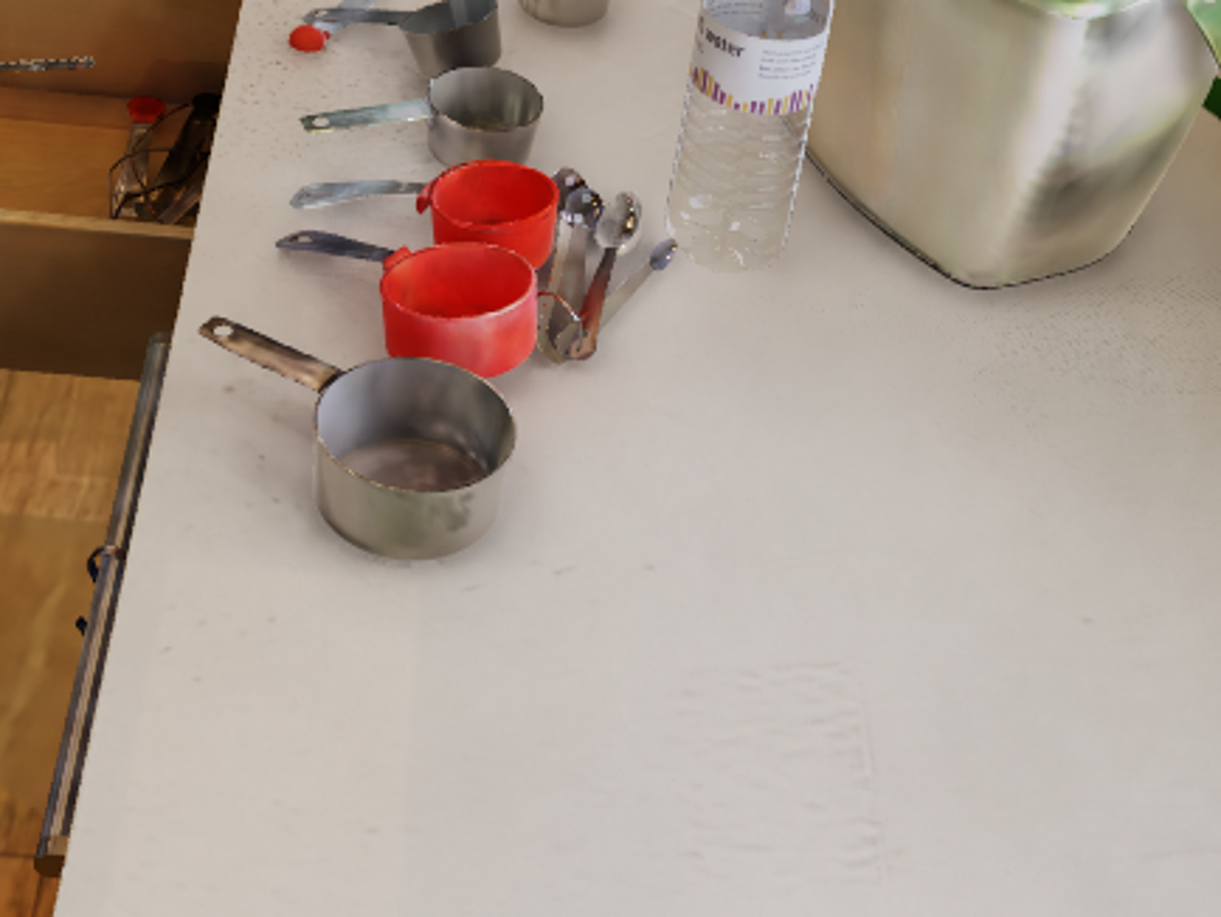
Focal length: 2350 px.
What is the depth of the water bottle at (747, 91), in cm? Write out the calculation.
Real span ≈ 6.2 cm
Edge pixels: (686, 81), (812, 102)
Apparent span = sqrt((812 - 686)^2 + (102 - 81)^2) = 128 px
Distance = focal length * real span / apparent span = 2350 * 6.2 / 128 = 113.8 cm
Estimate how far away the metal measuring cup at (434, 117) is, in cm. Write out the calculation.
Real span ≈ 13.1 cm
Edge pixels: (301, 124), (540, 113)
Apparent span = sqrt((540 - 301)^2 + (124 - 113)^2) = 239 px
Distance = focal length * real span / apparent span = 2350 * 13.1 / 239 = 128.8 cm
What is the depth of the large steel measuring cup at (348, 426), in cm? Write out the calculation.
Real span ≈ 7.4 cm
Edge pixels: (328, 525), (361, 363)
Apparent span = sqrt((361 - 328)^2 + (525 - 363)^2) = 165 px
Distance = focal length * real span / apparent span = 2350 * 7.4 / 165 = 105.4 cm
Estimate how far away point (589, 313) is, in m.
1.127
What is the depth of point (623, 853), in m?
0.883
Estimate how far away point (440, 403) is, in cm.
104.3
